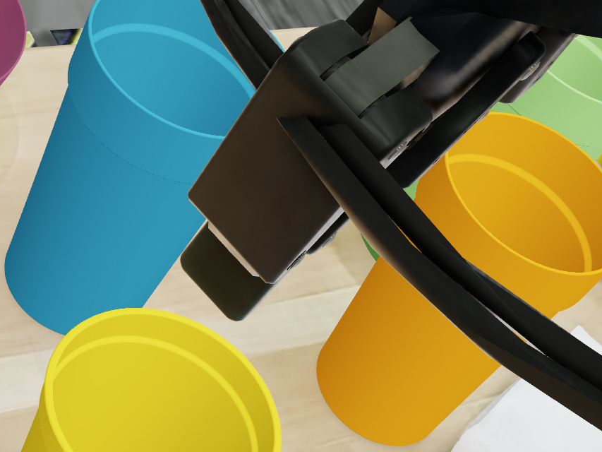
(1) Which of the two, the spot at (589, 403) or the spot at (20, 179), is further from the camera?
Solution: The spot at (20, 179) is the more distant one.
(2) Estimate depth: the spot at (35, 352). Answer in cm.
Solution: The depth is 71.5 centimetres.
(3) The spot at (317, 100) from the spot at (30, 124), distance in cm?
Solution: Looks like 51.9 centimetres.
(4) Which is closer: the spot at (255, 189), the spot at (30, 124)?
Solution: The spot at (255, 189) is in front.
(5) Quick one: depth of the spot at (360, 207) in cm?
Solution: Depth: 28.5 centimetres.
(6) What is the distance between the camera and the spot at (317, 100) in cm?
Solution: Somewhere near 30.1 centimetres.
